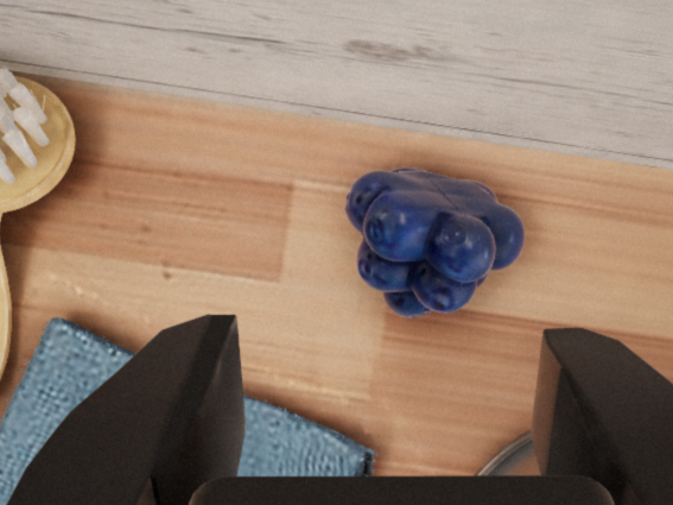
**Question:** The blue grapes @ <439, 253> width? Roughly is fine.
**Answer:** roughly 0.04m

**Question:** How far are the blue grapes @ <439, 253> and the yellow brush @ <23, 157> from each other? Roughly is fine.
**Answer:** About 0.11m.

